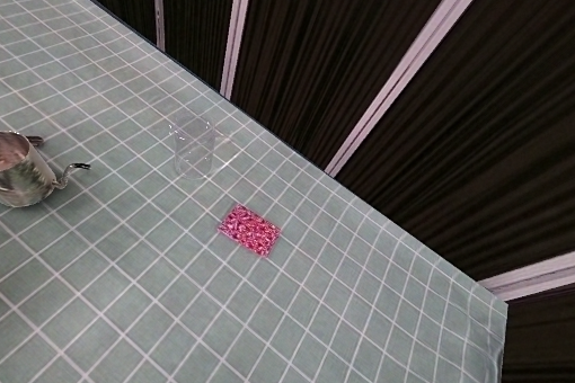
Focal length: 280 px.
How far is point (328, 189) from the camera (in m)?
0.566
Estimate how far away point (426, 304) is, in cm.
48.8
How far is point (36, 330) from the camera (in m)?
0.325
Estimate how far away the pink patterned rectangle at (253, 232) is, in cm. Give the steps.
True size ≈ 9.0 cm
Edge pixels: (227, 216), (273, 244)
Apparent size = √((273 - 227)² + (244 - 216)²) = 54 px
Distance = focal length · true size / apparent size = 280 · 9.0 / 54 = 46.7 cm
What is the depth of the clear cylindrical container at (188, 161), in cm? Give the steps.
True size ≈ 5.7 cm
Edge pixels: (175, 145), (213, 145)
Apparent size = 213 - 175 = 38 px
Distance = focal length · true size / apparent size = 280 · 5.7 / 38 = 42.0 cm
